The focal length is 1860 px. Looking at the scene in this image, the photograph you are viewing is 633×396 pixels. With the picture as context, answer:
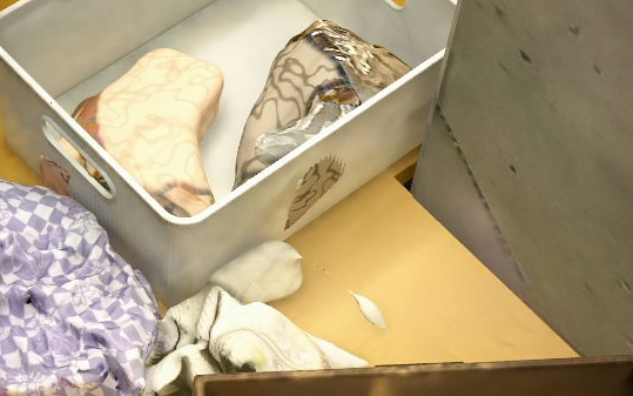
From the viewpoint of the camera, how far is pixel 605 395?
148.3cm

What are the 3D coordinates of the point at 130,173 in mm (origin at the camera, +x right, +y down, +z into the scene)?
(-172, -23, 1732)

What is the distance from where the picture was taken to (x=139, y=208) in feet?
5.41

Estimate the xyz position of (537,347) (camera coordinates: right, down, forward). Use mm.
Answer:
(209, 141, 1762)

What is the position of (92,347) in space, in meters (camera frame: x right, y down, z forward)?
(-0.197, 0.131, 1.639)

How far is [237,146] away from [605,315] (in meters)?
0.41

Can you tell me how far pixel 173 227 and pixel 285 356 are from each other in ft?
0.51

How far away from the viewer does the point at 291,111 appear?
1787 mm

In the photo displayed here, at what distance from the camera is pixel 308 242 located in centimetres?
180.4

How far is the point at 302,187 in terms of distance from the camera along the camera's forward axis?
5.680ft

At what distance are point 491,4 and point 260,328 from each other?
349 millimetres

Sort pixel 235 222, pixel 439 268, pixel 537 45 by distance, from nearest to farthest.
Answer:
pixel 537 45 < pixel 235 222 < pixel 439 268

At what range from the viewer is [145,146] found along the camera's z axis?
176.1 centimetres

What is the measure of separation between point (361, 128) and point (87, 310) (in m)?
0.31

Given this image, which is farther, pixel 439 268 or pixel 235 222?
pixel 439 268

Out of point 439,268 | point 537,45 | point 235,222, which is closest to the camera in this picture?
point 537,45

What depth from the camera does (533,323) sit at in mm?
1777

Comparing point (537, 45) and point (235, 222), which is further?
point (235, 222)

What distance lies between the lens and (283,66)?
1805 mm

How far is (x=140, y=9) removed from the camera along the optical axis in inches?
73.68

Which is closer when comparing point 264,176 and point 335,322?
point 264,176

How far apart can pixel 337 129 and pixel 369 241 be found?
15.8 centimetres

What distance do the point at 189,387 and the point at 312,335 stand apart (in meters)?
0.15
